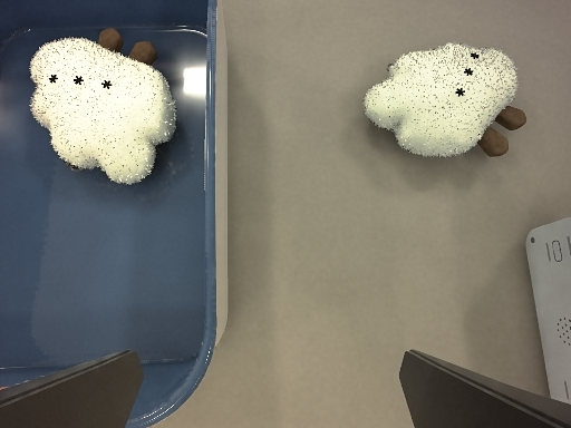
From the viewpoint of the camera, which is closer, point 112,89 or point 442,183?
point 112,89

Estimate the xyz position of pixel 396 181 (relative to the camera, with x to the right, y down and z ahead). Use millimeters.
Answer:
(83, -25, 255)

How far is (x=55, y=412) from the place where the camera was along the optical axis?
62 mm

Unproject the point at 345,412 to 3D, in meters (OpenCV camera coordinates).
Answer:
(0.037, 0.125, 0.214)

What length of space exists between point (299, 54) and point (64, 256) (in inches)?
9.19

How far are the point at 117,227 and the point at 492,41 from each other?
13.16 inches

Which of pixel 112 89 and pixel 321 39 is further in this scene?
pixel 321 39

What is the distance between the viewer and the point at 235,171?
25.4 centimetres

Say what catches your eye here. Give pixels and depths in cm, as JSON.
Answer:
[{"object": "white cloud plush toy", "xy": [462, 98], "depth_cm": 22.2}]

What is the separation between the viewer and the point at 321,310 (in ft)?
0.754

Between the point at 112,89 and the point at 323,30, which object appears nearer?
the point at 112,89

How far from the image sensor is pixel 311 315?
22.9 cm

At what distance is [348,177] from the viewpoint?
0.255 m

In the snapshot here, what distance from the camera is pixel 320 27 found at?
0.947 feet

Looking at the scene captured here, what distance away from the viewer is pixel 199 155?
25.3 centimetres

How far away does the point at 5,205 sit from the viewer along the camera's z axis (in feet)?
0.787

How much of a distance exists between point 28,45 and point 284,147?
223 mm

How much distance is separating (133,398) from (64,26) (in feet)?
1.007
